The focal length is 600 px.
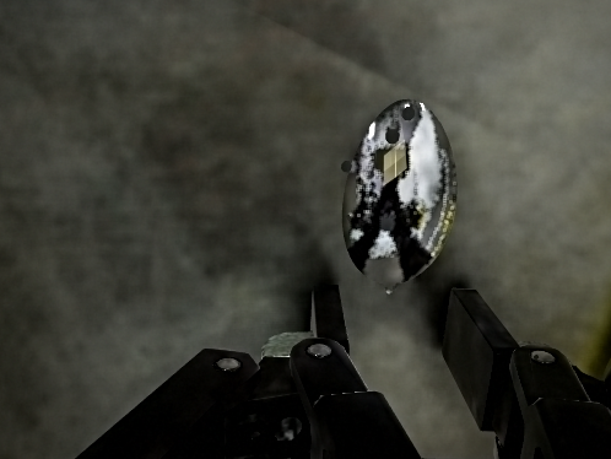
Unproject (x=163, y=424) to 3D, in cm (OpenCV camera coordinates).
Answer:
(-2.3, 3.1, 9.7)

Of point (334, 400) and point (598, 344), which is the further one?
point (598, 344)

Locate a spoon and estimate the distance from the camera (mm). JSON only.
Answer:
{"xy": [383, 192], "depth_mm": 152}

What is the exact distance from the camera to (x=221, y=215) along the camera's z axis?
0.152m

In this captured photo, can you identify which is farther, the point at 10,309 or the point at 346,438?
the point at 10,309

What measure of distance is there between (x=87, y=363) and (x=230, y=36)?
9.1cm

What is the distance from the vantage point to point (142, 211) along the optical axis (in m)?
0.149

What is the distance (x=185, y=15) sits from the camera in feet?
0.451

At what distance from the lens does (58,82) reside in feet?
0.452

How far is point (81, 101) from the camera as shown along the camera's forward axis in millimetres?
140

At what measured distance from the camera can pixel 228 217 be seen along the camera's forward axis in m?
0.153

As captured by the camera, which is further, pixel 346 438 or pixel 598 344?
pixel 598 344

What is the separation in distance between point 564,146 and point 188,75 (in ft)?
0.323

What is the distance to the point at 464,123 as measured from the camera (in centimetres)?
15.5

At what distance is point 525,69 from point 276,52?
62mm

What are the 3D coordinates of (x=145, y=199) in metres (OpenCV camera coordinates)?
(-0.039, -0.007, 0.148)

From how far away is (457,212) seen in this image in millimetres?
162
